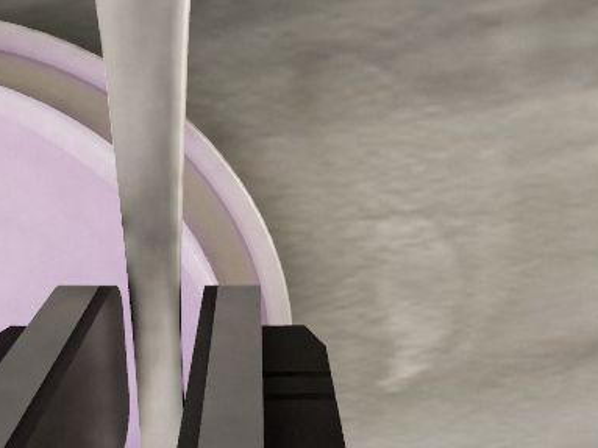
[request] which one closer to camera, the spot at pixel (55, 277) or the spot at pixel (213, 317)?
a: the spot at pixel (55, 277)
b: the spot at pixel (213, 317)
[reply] b
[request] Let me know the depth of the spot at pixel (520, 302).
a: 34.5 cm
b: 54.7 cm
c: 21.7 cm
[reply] c
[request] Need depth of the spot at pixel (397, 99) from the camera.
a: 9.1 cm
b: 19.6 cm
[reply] b
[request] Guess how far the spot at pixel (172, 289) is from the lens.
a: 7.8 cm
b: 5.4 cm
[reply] a
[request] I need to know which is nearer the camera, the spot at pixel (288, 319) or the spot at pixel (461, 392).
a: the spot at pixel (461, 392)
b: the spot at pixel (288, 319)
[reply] b
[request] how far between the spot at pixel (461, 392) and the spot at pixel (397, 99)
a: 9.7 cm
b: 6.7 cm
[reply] a
